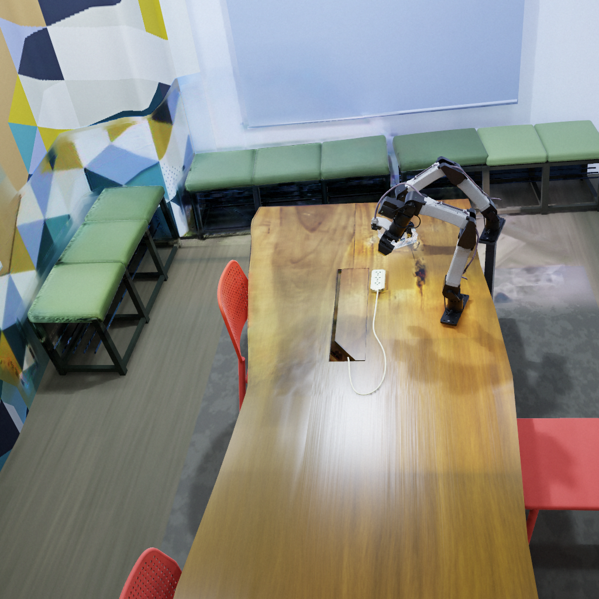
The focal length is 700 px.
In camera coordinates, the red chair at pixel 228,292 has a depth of ten feet.
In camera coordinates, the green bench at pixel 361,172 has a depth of fifteen feet.
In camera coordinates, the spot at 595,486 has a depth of eight feet.
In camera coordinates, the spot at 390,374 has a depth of nine feet.
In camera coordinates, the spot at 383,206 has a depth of nine feet.
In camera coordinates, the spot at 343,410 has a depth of eight feet.
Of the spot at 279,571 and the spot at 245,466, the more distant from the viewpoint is the spot at 245,466.
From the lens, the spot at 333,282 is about ten feet away.
